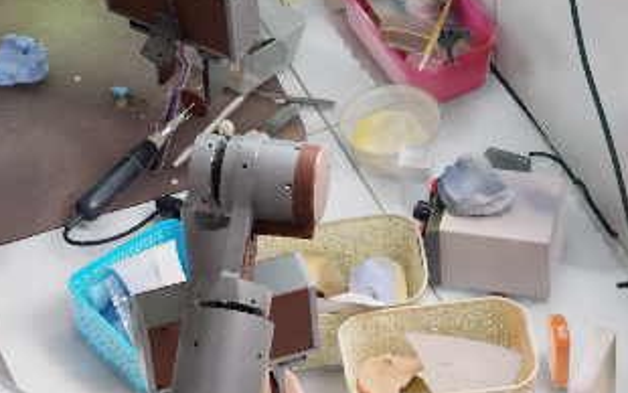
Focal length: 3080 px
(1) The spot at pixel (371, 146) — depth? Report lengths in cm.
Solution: roughly 306 cm
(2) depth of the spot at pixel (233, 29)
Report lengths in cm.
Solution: roughly 290 cm
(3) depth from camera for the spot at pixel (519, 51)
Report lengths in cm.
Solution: roughly 306 cm
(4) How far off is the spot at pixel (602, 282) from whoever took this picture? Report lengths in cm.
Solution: roughly 293 cm
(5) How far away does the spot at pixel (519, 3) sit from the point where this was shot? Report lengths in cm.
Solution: roughly 301 cm
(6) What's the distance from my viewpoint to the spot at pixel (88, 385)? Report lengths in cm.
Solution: roughly 288 cm
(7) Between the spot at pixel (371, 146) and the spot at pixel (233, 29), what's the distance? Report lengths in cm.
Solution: roughly 23 cm
